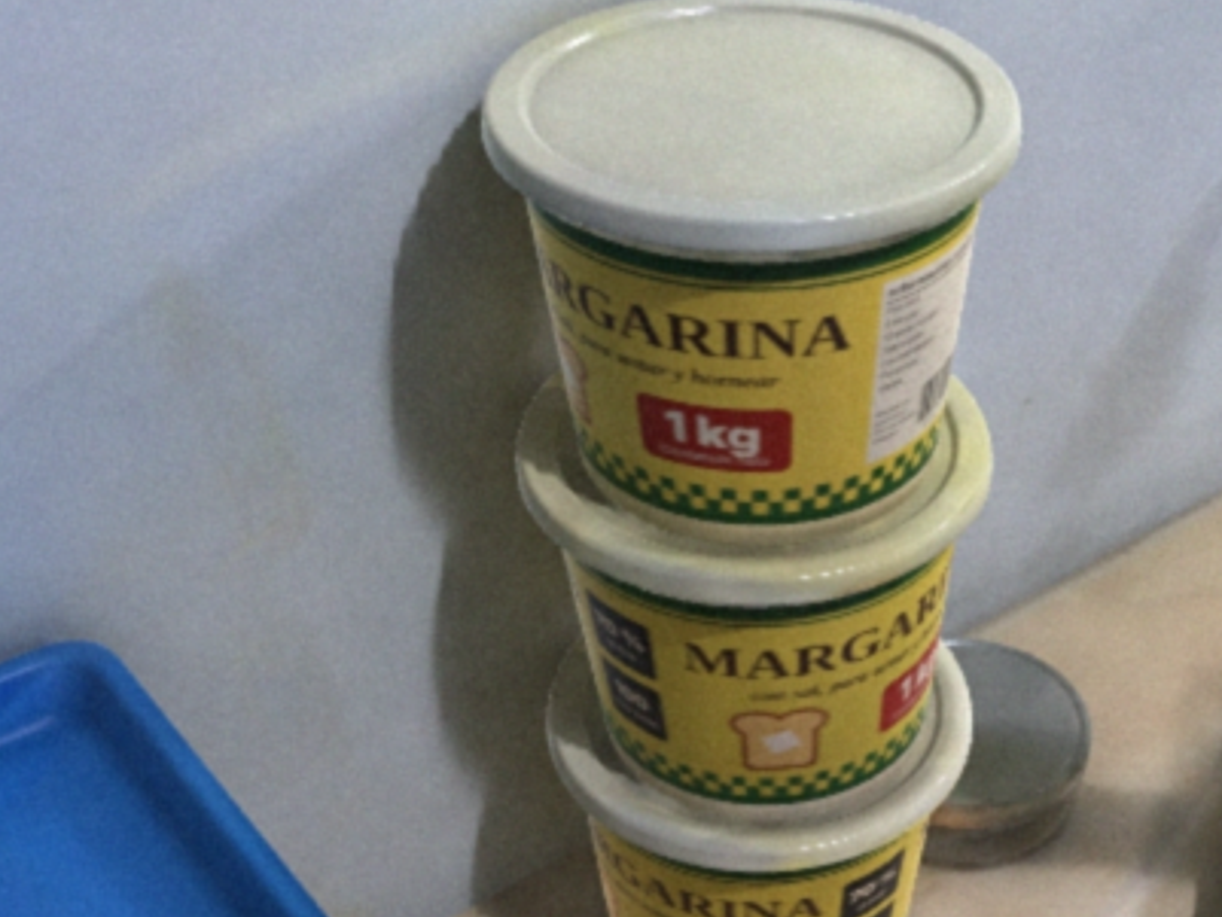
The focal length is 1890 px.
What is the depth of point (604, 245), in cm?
46.5
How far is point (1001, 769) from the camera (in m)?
0.71
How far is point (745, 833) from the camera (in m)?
0.58
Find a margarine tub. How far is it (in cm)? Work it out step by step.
Position in the image: (702, 254)
Edge pixels: (539, 268), (969, 268)
Size in pixels = 969 - 539 = 430 px
Real size ≈ 11.2 cm
Distance from the camera = focal length × real size / size in pixels = 1890 × 11.2 / 430 = 49.2 cm
